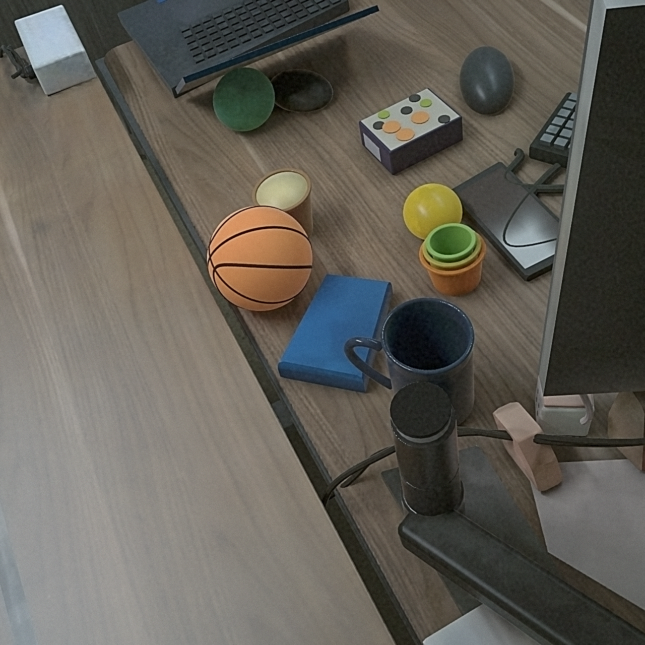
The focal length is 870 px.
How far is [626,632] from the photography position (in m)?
0.577

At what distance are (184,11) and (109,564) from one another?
89.4cm

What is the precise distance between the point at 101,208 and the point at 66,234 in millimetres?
51

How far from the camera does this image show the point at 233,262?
867 mm

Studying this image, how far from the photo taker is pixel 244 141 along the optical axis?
1131 millimetres

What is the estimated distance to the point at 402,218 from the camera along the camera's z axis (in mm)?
997

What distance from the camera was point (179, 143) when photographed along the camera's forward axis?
3.773 ft

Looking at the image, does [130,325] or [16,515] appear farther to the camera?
[130,325]

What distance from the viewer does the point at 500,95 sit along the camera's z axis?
1070 millimetres

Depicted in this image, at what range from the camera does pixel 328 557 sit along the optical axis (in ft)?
2.317

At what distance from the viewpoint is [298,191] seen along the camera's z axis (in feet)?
3.150

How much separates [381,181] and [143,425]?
1.383 ft

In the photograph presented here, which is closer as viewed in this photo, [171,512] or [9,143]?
[171,512]

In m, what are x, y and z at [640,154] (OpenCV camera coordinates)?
(0.163, -0.086, 0.445)

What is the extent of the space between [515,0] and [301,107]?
1.178ft

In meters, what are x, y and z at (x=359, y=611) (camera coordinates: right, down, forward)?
(0.029, 0.224, 0.674)

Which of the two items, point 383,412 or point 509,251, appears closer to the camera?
point 383,412

